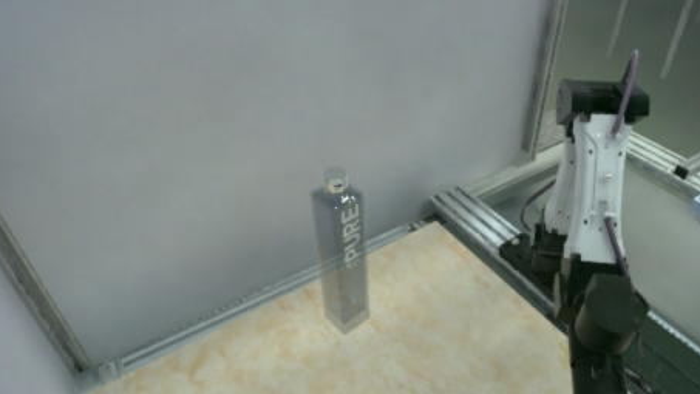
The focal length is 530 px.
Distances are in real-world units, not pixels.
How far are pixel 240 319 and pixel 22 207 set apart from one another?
14.70 inches

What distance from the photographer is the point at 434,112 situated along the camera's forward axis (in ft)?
3.48

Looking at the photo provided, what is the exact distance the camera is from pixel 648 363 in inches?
31.97

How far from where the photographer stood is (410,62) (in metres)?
0.96

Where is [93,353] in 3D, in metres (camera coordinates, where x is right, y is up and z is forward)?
(-0.444, -0.271, 0.954)

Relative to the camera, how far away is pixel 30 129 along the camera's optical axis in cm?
71.2

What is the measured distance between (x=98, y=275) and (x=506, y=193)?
0.85 metres

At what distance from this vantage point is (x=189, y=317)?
40.58 inches

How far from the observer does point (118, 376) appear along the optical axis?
34.92 inches

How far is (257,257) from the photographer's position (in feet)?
3.41

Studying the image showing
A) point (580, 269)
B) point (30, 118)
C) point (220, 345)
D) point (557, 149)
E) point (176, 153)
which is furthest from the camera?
point (557, 149)

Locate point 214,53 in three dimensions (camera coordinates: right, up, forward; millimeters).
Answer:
(-194, 206, 781)

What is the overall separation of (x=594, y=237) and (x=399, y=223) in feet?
1.96

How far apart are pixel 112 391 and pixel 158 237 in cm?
24.7

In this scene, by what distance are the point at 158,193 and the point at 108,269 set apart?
0.498 ft

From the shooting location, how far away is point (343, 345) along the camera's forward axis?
2.914ft

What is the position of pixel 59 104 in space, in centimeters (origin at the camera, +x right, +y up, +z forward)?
(-37.3, 11.9, 71.4)

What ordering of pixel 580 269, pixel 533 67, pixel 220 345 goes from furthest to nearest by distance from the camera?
pixel 533 67 > pixel 220 345 > pixel 580 269

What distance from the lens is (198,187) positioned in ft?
2.92

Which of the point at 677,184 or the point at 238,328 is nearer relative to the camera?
the point at 238,328

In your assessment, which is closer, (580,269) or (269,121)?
(580,269)

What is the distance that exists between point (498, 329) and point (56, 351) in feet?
2.31

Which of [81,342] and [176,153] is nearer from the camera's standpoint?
[176,153]
